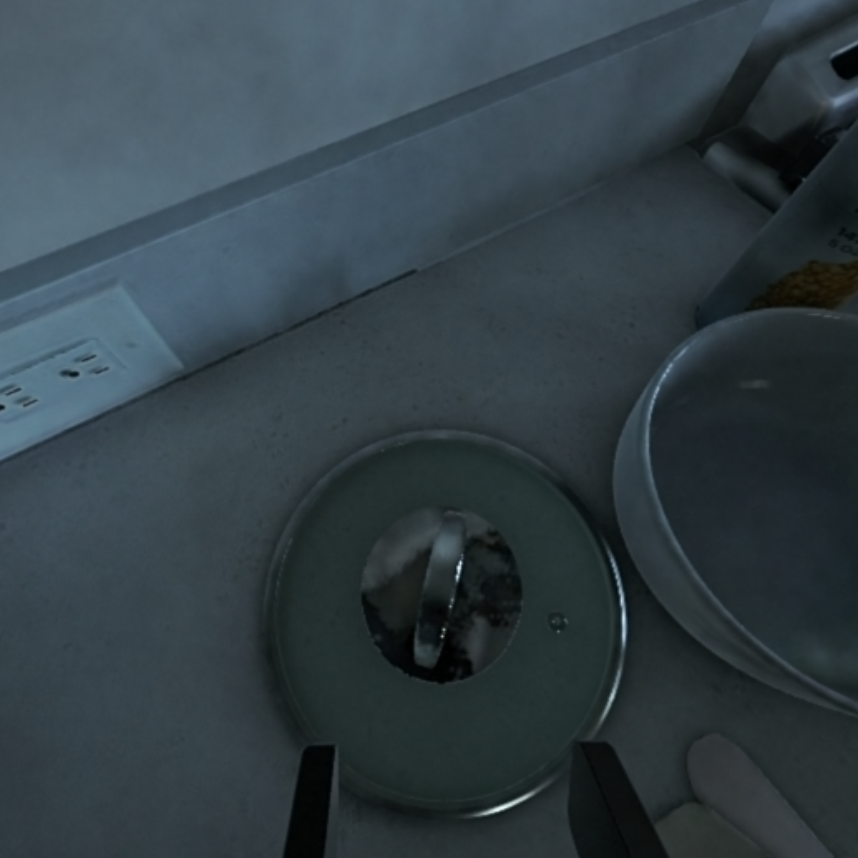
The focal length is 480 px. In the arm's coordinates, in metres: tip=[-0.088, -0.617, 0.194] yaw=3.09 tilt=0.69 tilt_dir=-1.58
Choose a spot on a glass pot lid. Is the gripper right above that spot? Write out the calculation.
Glass pot lid: pixel (443, 565)
Going straight down, the gripper lands at: (428, 703)
Error right in the picture: about 0.006 m
Error up in the picture: about 0.051 m
Picture right, in the arm's axes = (cos(yaw), sin(yaw)) = (cos(3.09), sin(3.09)) = (-0.999, 0.052)
Picture up, in the arm's axes = (-sin(yaw), cos(yaw)) = (-0.052, -0.999)
Move = error right * picture right + error up * picture up = 0.006 * (-0.999, 0.052) + 0.051 * (-0.052, -0.999) = (-0.009, -0.051) m
New position = tip + move = (-0.088, -0.617) + (-0.009, -0.051) = (-0.097, -0.668) m
Distance to move = sqrt((-0.009)^2 + (-0.051)^2) = 0.052 m
Lined up (within 0.02 m)? 0.052 >= 0.02, so no
